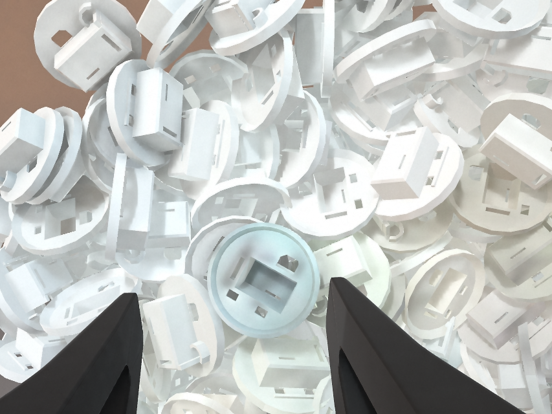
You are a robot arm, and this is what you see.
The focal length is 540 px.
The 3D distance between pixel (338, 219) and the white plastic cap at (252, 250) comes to 3.1 centimeters.
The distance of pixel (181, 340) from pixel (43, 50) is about 10.1 centimeters.
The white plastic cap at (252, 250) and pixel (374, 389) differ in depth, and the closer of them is pixel (374, 389).
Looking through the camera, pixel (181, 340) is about 16.1 centimeters away.
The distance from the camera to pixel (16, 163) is 16.6 centimeters.
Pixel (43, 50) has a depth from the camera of 16.7 centimeters.
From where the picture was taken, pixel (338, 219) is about 17.0 centimeters away.
